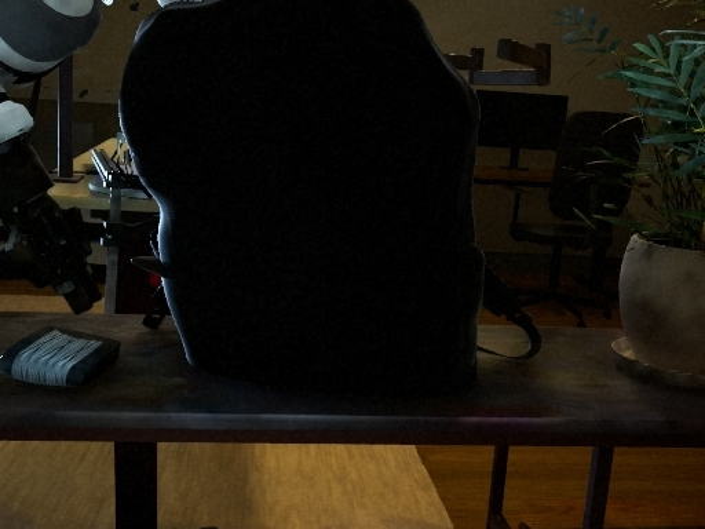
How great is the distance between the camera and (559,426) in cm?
79.2

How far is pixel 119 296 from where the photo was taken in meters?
1.434

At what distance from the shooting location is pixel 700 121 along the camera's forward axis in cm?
79.9

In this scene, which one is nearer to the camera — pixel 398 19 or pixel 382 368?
pixel 398 19

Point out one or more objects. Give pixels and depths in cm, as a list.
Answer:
- green potted palm plant [676, 126]: 90.4 cm
- black backpack [314, 131]: 73.6 cm
- saucer [665, 376]: 90.9 cm

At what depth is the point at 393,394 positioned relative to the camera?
813 millimetres

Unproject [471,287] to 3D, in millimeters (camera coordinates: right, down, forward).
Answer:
(121, 23, 796)

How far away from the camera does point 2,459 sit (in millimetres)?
2228

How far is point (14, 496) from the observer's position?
80.10 inches

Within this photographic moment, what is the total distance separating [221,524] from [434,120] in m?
1.524

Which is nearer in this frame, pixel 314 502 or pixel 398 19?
pixel 398 19

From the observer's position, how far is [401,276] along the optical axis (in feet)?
2.515

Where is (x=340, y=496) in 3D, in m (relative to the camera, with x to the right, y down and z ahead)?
(-0.032, 0.637, 2.151)

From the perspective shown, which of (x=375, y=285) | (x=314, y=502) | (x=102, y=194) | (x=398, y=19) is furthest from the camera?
(x=314, y=502)

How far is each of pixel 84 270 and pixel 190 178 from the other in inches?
6.33

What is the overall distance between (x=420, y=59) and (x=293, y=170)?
6.14 inches

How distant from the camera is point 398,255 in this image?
760 mm

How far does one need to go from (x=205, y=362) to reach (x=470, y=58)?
939 mm
